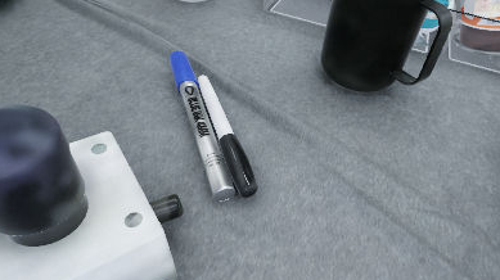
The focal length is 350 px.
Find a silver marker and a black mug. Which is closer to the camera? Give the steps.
Silver marker: pixel (216, 180), depth ≈ 22.3 cm
Black mug: pixel (369, 14), depth ≈ 26.7 cm
Depths: 22.3 < 26.7
Closer to the camera: silver marker
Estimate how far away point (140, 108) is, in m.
0.28
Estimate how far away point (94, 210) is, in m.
0.15
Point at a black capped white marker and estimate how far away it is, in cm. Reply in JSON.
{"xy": [220, 122], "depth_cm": 26.3}
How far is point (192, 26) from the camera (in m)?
0.38
